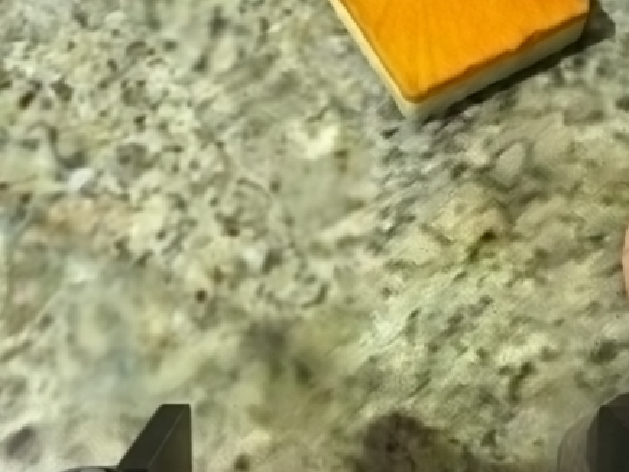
**Report the point-to-point distance between point (522,388) and point (542,157). [inches]**
About 3.0 in

**Report the point-to-point distance between point (116,270) and point (531,422). [inches]**
About 5.3 in

**Report the point-to-point distance between point (421,5) and point (217,149). [inches]**
About 3.3 in

**Distance of point (217,149) from the lens (inches)?**
About 10.2 in

**Could you estimate how far point (522,388) is from the camera (inches)?**
About 8.6 in

**does point (421,5) exceed 20 in in distance from the camera
Reply YES or NO.**
NO

**How far off is point (531,422) from whoever took this picture (inches)?**
About 8.5 in

**From this vantage point, how far off is point (116,270) (inches)?**
About 9.7 in

